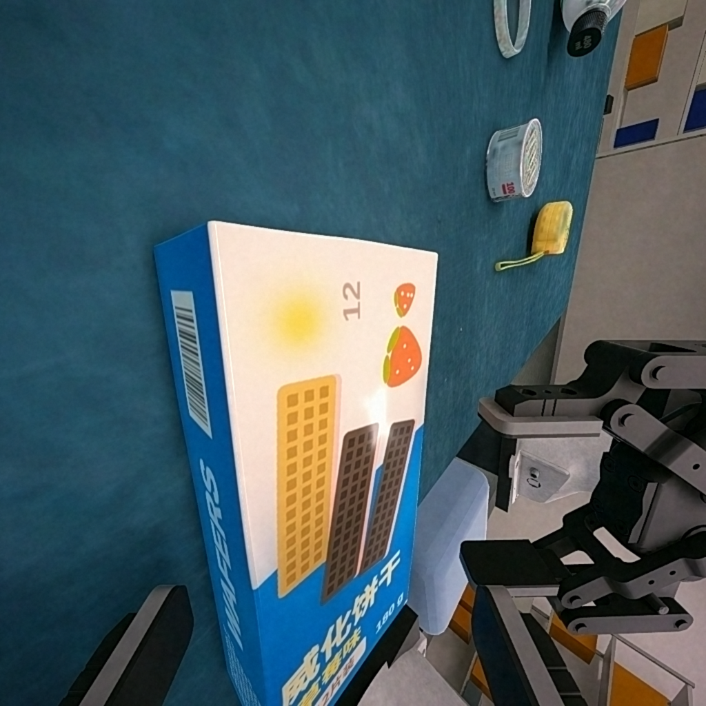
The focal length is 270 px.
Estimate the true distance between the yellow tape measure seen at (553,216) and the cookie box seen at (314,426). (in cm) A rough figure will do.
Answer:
43 centimeters
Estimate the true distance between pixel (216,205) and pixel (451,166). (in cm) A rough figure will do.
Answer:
19 centimeters
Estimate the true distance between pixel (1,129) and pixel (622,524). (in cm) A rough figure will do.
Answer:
25 centimeters
